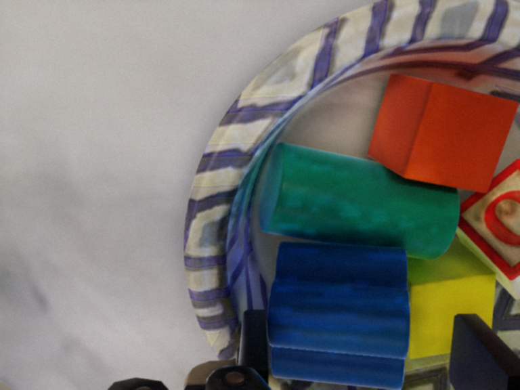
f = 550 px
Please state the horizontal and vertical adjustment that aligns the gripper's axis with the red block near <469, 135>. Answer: right 3.4 cm, up 5.9 cm
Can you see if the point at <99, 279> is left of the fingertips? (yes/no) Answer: yes
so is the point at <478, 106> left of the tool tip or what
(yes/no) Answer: no
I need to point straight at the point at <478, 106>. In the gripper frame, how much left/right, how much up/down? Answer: right 3.5 cm, up 6.8 cm
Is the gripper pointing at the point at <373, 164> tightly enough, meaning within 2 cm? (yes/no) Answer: no
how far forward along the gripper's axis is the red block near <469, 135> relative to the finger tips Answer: approx. 1.2 cm
